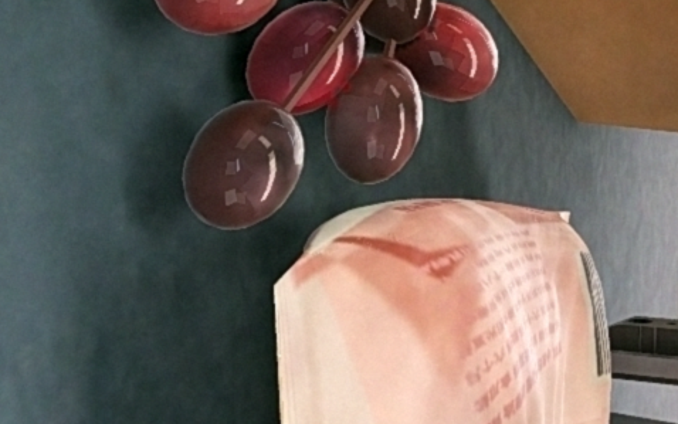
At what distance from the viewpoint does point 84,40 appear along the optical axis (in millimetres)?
184

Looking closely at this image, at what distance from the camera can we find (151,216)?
0.199 m

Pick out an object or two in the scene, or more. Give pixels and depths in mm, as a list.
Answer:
- pale pink snack bag [382,365]: 193 mm

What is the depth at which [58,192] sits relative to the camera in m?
0.179

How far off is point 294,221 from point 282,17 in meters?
0.043

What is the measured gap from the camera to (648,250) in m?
0.501

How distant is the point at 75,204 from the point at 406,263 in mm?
55

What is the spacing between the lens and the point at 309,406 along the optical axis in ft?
0.600

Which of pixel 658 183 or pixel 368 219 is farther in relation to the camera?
pixel 658 183

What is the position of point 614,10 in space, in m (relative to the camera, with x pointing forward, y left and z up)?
(0.313, -0.071, 0.052)

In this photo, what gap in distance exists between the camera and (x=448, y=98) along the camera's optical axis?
9.30 inches

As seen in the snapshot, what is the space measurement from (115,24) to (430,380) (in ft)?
0.247

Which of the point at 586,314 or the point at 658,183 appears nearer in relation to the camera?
the point at 586,314

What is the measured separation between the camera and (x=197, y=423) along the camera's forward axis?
21.2 cm

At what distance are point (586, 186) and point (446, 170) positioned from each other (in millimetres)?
124

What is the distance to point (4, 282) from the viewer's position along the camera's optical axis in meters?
0.170

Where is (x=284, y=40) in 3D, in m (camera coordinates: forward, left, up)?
(0.214, 0.009, 0.030)
